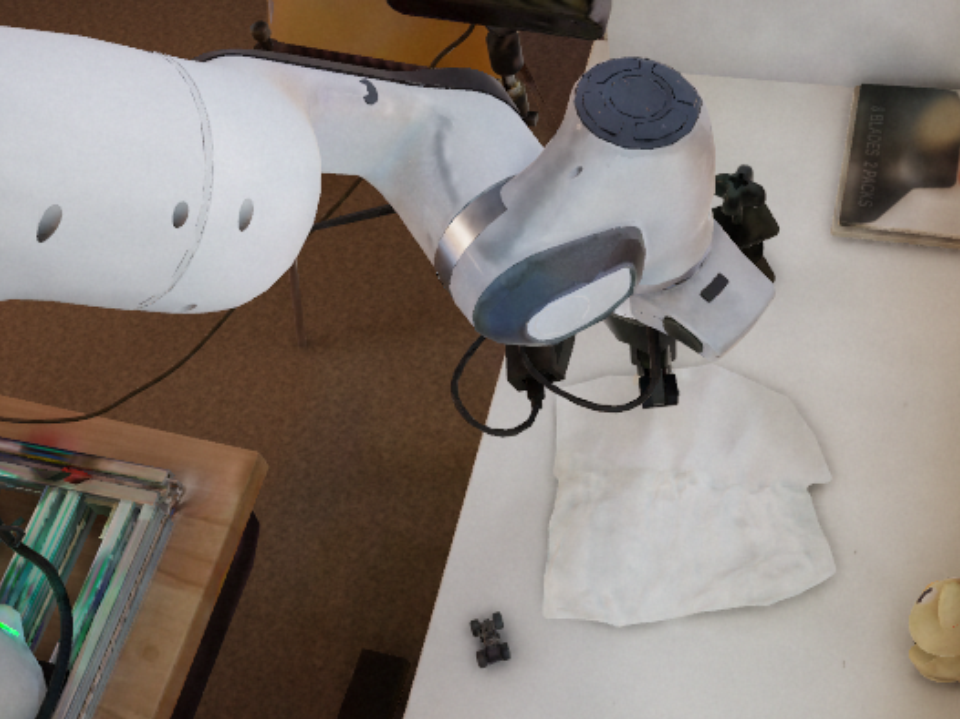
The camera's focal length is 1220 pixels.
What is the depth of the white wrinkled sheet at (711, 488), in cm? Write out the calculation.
Real size ≈ 21.5 cm
Edge pixels: (553, 511), (830, 471)
Size in pixels = sqrt((830 - 553)^2 + (511 - 471)^2) = 280 px
Depth = focal length * real size / size in pixels = 1220 * 21.5 / 280 = 93.7 cm
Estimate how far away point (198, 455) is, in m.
1.127
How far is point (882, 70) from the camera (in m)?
1.095
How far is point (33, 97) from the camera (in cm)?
44.2
